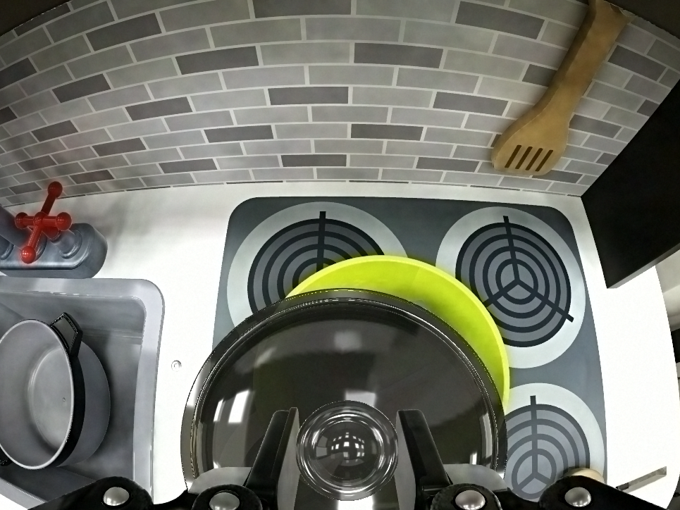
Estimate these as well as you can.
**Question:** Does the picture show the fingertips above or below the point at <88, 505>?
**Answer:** The fingertips appear above the point at <88, 505> in the picture.

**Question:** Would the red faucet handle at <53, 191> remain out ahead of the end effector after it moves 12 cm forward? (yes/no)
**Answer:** no

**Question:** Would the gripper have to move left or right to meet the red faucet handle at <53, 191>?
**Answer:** I'd say left.

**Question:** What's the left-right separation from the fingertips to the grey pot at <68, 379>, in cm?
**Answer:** 25.8 cm to the left, approximately.

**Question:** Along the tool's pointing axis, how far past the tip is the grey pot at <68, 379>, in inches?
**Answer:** Approx. 5.8 in.

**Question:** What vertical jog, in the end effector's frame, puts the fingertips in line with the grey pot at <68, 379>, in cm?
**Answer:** The TCP, moving up or down in gripper coordinates to center on the grey pot at <68, 379>, needs to go 6.0 cm down.

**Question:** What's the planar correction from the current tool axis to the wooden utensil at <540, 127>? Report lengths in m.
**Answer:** Go 0.112 m to the right and 0.127 m up.

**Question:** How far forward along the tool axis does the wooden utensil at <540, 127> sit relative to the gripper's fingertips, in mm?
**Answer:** Roughly 92 mm.

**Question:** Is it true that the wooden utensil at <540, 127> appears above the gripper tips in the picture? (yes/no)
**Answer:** Yes.

